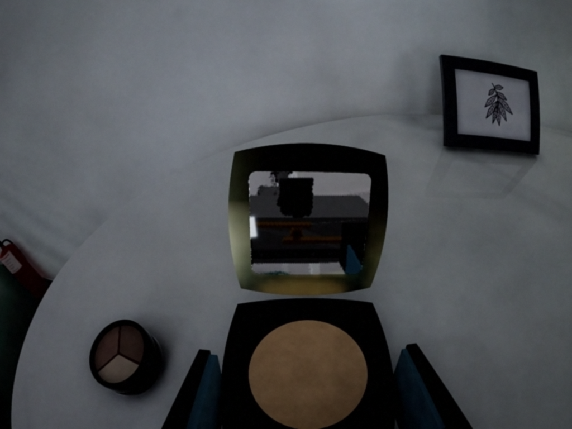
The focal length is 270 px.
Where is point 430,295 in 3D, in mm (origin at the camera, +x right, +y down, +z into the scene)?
(96, 53, 156)

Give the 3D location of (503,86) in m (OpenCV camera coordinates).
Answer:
(0.281, -0.166, 0.245)

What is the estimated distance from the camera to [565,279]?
130 mm

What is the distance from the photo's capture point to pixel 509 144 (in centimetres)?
26.2

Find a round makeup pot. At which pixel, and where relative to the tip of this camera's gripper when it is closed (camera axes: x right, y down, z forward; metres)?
(118, 358), offset (-0.113, 0.024, 0.037)

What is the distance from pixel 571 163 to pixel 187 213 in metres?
0.52

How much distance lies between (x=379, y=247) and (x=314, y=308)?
4.0 centimetres

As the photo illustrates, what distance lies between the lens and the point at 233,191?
10.5 centimetres

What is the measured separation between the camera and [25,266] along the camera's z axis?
102.8cm

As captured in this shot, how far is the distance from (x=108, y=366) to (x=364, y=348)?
0.492 ft

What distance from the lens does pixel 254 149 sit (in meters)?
0.10

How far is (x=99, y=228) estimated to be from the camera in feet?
0.89

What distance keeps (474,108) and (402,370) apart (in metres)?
0.33

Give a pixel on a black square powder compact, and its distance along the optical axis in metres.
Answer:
(300, 211), 0.107 metres

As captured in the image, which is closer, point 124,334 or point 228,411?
point 228,411

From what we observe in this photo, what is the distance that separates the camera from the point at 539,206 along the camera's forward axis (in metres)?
0.19

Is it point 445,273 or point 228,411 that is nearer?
point 228,411

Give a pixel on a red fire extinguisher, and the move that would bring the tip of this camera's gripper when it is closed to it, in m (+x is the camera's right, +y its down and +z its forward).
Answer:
(38, 289), offset (-1.485, 0.380, 1.007)

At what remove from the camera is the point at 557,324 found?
0.11 metres

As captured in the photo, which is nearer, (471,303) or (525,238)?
(471,303)
